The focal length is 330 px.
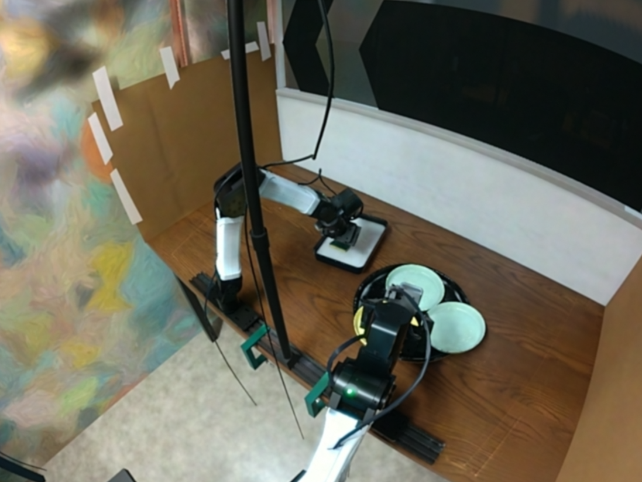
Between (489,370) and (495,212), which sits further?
(495,212)

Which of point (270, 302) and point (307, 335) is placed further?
point (307, 335)

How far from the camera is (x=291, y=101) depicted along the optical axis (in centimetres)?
139.6

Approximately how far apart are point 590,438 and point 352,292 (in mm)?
804

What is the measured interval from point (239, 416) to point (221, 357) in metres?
0.355

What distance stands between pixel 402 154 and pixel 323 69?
48.4cm

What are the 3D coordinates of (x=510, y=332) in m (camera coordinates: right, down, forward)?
(0.568, 0.280, 0.857)

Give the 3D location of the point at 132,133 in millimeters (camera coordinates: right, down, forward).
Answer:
(-669, -374, 991)

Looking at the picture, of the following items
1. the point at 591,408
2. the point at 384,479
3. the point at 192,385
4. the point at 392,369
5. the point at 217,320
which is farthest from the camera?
the point at 217,320

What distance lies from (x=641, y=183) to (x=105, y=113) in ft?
5.585

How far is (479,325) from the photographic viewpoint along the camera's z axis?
0.849 meters

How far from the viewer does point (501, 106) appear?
0.856 meters

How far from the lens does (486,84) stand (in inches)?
33.43

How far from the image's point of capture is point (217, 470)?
1.189 meters

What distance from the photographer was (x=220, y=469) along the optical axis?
1.192 m

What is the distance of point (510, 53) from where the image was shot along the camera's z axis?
74.0 centimetres

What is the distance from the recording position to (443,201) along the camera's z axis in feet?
3.808

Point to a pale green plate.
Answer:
(465, 332)
